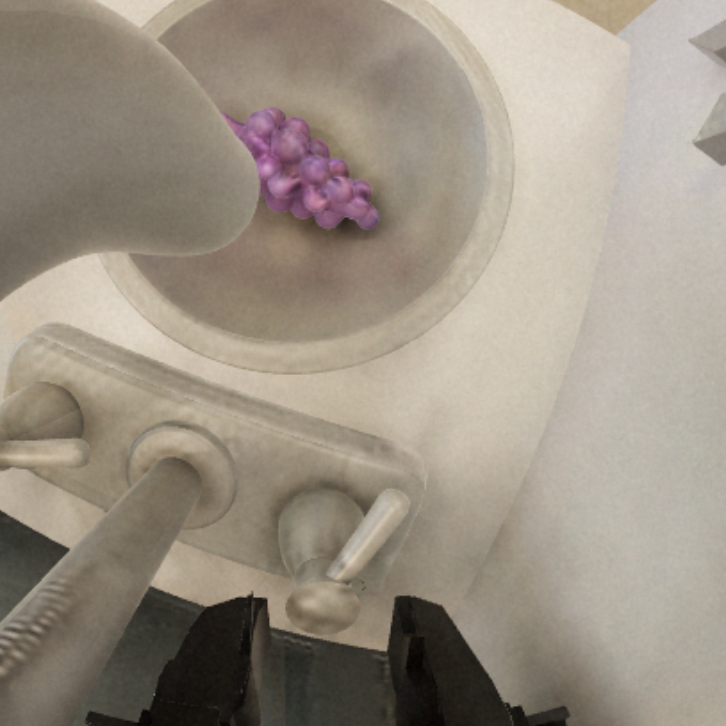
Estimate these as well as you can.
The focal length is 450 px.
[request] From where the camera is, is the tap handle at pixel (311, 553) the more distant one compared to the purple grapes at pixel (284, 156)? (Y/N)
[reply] N
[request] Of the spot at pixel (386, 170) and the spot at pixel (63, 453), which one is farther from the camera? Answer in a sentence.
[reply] That's the spot at pixel (386, 170).
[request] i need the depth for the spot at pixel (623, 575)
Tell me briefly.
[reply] 100 mm, roughly.
